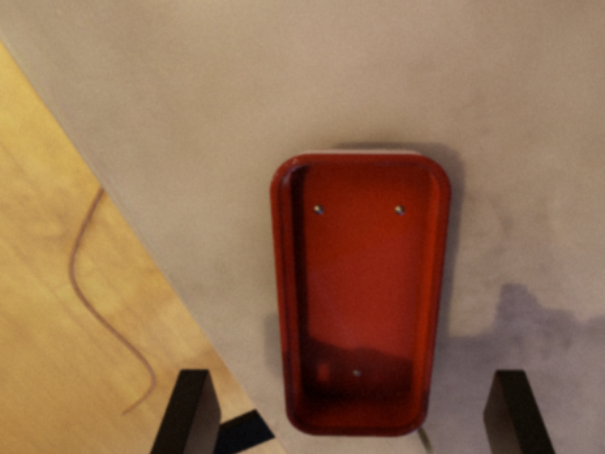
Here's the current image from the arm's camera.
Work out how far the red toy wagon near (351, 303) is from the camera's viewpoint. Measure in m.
roughly 0.155 metres

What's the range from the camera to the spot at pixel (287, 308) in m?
roughly 0.141 metres

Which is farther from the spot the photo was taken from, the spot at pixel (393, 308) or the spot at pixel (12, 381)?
the spot at pixel (12, 381)

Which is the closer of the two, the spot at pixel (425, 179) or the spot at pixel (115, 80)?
the spot at pixel (425, 179)

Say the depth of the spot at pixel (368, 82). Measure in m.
roughly 0.152 metres

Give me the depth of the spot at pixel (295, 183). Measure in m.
roughly 0.141 metres

